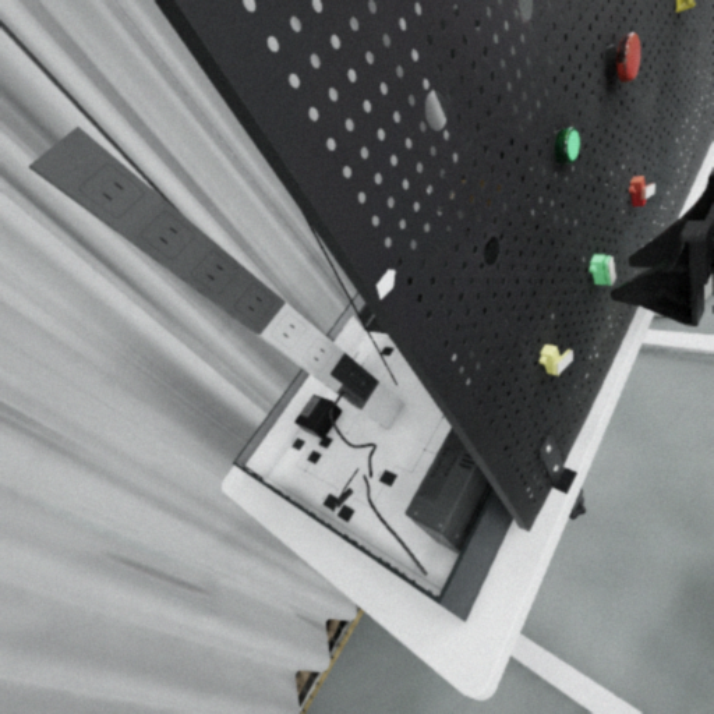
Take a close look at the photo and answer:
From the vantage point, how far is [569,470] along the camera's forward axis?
53.4 centimetres

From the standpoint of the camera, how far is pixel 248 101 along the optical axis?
0.19m

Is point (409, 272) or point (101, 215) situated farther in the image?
point (101, 215)

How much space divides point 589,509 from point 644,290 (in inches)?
42.49

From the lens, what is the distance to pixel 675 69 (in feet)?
1.83

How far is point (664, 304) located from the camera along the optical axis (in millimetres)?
413

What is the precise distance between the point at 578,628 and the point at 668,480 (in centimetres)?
47.1

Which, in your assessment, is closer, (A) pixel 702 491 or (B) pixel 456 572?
(B) pixel 456 572

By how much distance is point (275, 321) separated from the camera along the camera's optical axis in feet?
1.80

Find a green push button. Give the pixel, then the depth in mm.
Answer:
[564,147], 361 mm

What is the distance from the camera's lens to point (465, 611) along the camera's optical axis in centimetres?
48.7

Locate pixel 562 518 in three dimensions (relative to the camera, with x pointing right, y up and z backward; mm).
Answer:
(242, -189, -516)

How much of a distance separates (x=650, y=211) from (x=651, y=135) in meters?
0.10

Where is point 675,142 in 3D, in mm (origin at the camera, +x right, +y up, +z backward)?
(443, 298, -611)

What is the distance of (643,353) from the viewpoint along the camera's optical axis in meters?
1.49

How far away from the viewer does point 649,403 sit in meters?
1.37

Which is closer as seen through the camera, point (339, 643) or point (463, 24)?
point (463, 24)

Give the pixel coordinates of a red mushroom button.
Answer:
(628, 71)

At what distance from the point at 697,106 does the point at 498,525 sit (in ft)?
2.24
